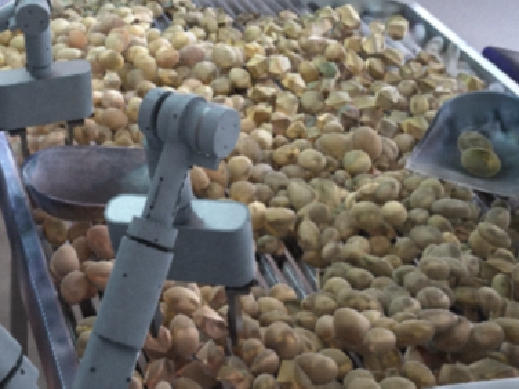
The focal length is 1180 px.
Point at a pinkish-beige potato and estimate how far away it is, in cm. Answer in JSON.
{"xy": [369, 140], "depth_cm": 191.3}
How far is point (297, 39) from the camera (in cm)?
234.2
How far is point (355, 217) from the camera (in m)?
1.76
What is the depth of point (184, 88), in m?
2.06
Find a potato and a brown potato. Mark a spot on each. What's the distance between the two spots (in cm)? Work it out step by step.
Potato: at (486, 159), depth ≈ 187.6 cm
Brown potato: at (338, 146), depth ≈ 192.2 cm
Difference in the image plane ≈ 22.6 cm
Depth difference = 192.2 − 187.6 = 4.6 cm
Distance = √(difference in the image plane² + depth difference²) = √(22.6² + 4.6²) = 23.1 cm
